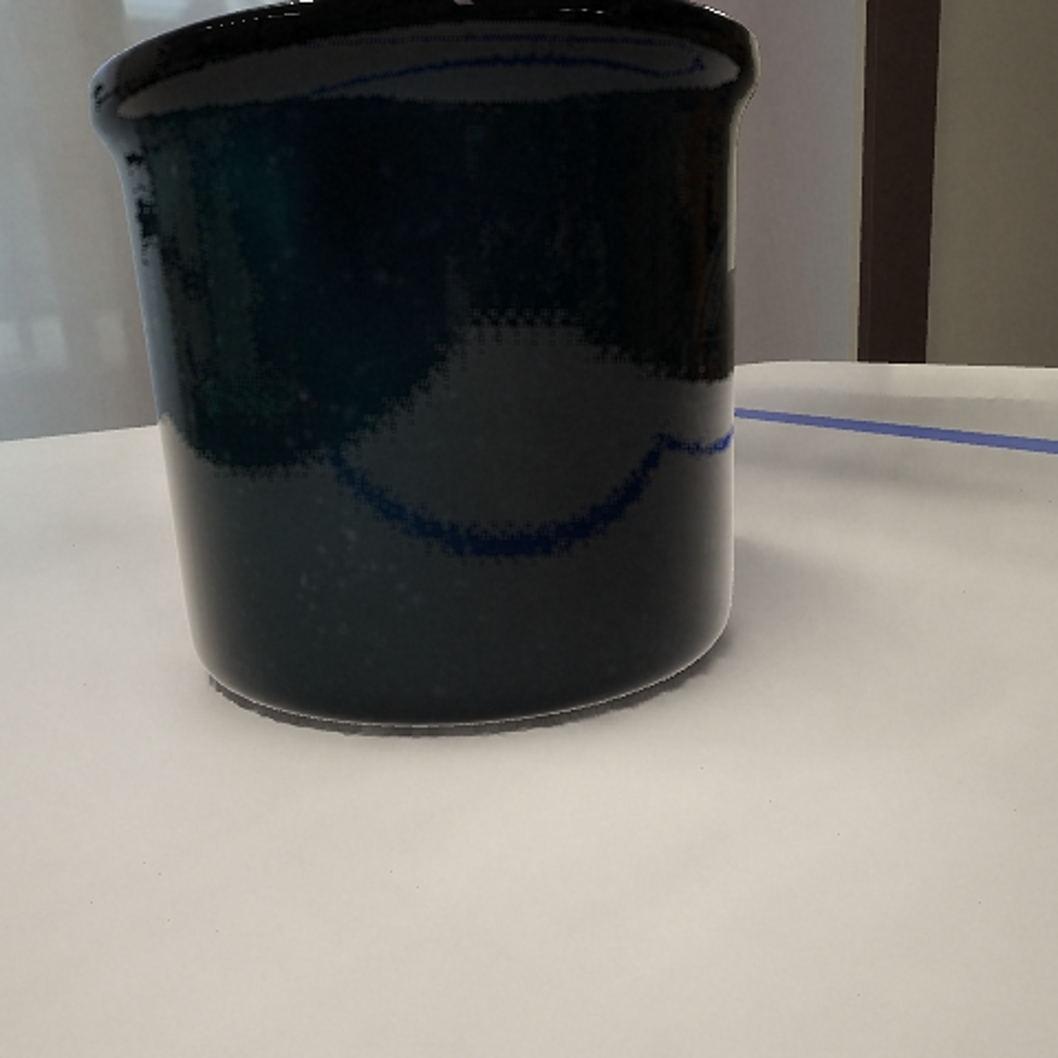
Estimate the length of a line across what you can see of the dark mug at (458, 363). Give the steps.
Actual span ≈ 8.4 cm
Endpoints: (150, 363), (733, 363)
Span in pixels = 733 − 150 = 583 px
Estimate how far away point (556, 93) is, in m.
0.113
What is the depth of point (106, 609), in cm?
20.4
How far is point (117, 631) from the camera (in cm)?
18.8
